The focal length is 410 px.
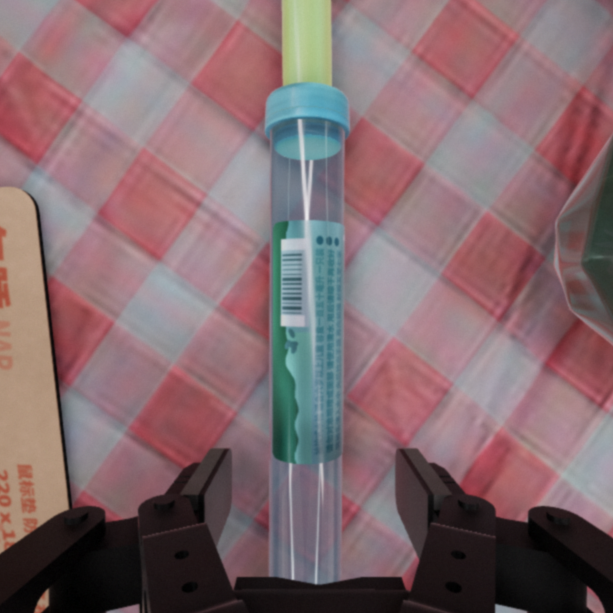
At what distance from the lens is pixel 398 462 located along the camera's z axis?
0.463 ft

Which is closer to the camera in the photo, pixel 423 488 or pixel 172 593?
pixel 172 593

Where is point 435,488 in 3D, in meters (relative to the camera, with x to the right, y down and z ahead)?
(0.035, 0.049, 0.112)

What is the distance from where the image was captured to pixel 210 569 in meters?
0.070

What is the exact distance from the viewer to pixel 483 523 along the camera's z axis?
0.093 meters

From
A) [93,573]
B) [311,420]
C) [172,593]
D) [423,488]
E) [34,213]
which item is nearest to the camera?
[172,593]

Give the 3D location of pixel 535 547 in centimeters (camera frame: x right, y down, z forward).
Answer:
(5.1, 5.4, 9.2)

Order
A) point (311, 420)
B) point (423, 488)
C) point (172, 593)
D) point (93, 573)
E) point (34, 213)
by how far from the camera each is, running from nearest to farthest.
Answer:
point (172, 593) < point (93, 573) < point (423, 488) < point (311, 420) < point (34, 213)

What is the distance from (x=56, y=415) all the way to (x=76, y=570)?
3.57 inches

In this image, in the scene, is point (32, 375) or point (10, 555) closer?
point (10, 555)

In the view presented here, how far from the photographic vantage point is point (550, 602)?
0.297 ft

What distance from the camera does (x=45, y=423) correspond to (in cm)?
16.5

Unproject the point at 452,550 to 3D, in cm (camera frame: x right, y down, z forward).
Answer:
(2.6, 4.4, 7.5)

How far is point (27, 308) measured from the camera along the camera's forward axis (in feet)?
0.537

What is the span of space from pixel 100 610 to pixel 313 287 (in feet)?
0.324

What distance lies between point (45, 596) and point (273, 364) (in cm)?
13.6

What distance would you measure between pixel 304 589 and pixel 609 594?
0.055 metres

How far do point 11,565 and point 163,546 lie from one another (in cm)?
3.0

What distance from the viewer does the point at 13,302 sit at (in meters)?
0.164

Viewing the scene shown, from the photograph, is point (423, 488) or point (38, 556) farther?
point (423, 488)

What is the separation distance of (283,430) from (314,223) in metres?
0.070

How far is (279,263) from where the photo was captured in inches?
5.52

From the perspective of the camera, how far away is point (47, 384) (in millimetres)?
164
